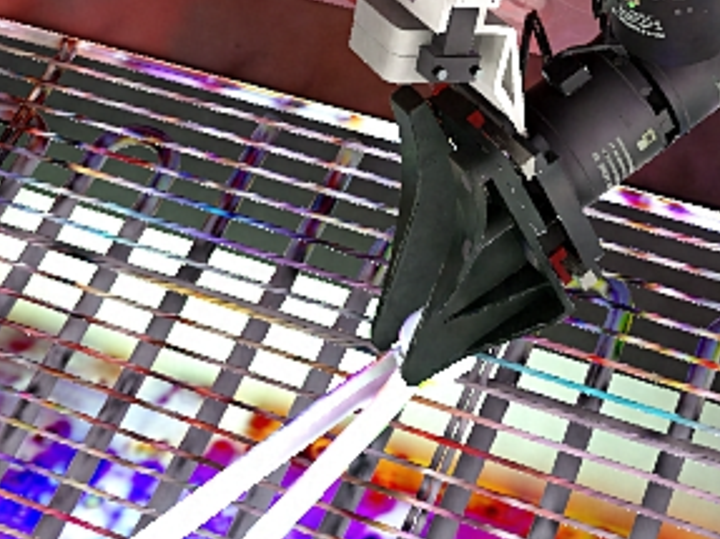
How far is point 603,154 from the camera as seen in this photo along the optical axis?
26.51 inches

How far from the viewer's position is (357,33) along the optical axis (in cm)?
64.7

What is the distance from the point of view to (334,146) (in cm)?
88.9

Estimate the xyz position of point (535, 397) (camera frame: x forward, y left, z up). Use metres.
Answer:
(0.772, -0.084, -0.062)

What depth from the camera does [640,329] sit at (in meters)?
0.914

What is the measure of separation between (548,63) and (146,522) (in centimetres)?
28.3

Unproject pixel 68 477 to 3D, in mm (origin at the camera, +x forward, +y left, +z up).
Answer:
(763, 141, -101)

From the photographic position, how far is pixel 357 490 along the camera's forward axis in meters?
0.754

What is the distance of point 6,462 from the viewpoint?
0.776 m

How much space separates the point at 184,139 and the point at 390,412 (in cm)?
29.5

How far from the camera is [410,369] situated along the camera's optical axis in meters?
0.705

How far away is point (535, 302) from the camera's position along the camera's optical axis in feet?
2.334

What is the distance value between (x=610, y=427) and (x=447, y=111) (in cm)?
17.7

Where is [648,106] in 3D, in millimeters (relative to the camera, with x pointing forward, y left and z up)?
(673, -120, 68)

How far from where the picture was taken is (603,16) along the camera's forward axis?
677mm
